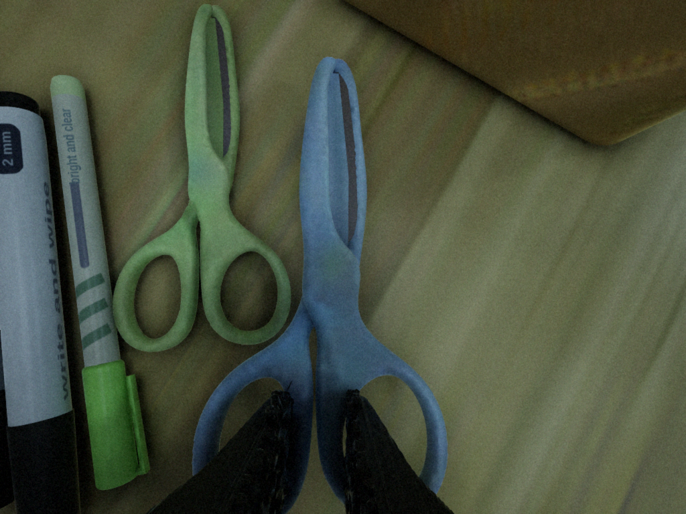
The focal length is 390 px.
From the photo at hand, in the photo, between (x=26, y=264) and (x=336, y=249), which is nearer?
(x=336, y=249)

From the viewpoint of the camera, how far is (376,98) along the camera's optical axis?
154mm

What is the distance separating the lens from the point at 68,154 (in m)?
0.134

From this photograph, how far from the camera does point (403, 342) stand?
0.144m

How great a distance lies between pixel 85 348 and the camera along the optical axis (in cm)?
12.7

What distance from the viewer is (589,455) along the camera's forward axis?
14.3cm

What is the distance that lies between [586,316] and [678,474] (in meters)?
0.066

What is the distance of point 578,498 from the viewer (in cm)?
14.1

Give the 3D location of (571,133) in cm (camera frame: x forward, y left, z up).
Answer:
(15.6, -9.2, 5.0)

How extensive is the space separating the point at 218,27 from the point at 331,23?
0.044 meters

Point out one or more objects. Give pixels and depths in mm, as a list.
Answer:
- green highlighter pen (90,317): 128 mm
- blue scissors (331,287): 100 mm
- green scissors (217,242): 136 mm

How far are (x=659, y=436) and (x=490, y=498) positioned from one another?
0.068 m

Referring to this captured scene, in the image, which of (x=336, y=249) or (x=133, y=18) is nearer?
(x=336, y=249)

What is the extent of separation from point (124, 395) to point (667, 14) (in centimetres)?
19.0

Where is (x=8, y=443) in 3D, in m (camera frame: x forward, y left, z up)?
(0.119, 0.103, -0.057)

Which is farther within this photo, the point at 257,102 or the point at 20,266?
the point at 257,102

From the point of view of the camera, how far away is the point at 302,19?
15.6cm

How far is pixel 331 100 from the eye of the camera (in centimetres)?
11.6
